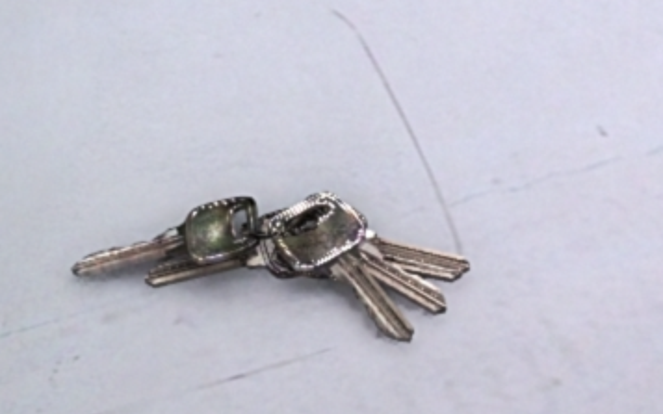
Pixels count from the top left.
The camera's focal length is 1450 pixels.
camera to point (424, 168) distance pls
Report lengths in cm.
42.8 cm, roughly.
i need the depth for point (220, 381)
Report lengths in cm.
Approximately 38.1 cm.
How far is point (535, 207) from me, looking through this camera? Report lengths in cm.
It's 41.4 cm away.
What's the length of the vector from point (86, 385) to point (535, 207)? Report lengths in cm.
Roughly 13.4 cm in a straight line.
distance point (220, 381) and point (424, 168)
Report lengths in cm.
9.3 cm or so.
